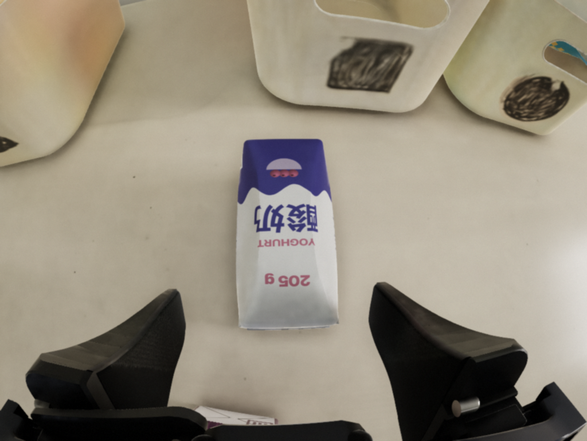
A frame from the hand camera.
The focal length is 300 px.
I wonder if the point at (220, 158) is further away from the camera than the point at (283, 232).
yes
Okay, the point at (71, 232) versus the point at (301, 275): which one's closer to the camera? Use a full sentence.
Of the point at (71, 232) and the point at (301, 275), the one in front from the camera's view is the point at (301, 275).
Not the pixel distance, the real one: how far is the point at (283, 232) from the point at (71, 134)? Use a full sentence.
Taking depth into account, the point at (283, 232) and the point at (71, 134) are 218 millimeters apart.
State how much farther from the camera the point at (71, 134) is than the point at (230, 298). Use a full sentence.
Behind the point at (230, 298), at a greater camera distance, sits the point at (71, 134), by 32 millimeters.
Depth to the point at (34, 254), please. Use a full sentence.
The image puts the point at (34, 254) at a depth of 178 millimeters.
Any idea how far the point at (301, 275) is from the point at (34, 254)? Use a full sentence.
Going straight from the point at (301, 275) to the point at (34, 254) covers 214 millimeters.
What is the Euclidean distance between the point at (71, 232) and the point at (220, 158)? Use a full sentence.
From the point at (71, 232) to the point at (220, 158) it is 130 millimeters.
